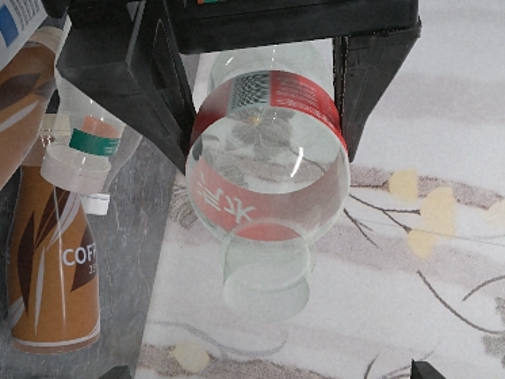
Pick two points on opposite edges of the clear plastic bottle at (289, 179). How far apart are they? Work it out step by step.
Physical span ≈ 5.9 cm
Endpoints: (188, 197), (350, 169)
Apparent span = sqrt((350 - 188)^2 + (197 - 169)^2) = 164 px
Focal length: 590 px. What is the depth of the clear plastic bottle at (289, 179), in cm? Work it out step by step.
Depth = focal length * physical span / apparent span = 590 * 5.9 / 164 = 21.2 cm
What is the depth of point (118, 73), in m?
0.174
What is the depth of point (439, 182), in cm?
70.9
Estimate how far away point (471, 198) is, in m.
0.703
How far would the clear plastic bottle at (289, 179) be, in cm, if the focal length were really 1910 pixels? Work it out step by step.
Depth = focal length * physical span / apparent span = 1910 * 5.9 / 164 = 68.7 cm
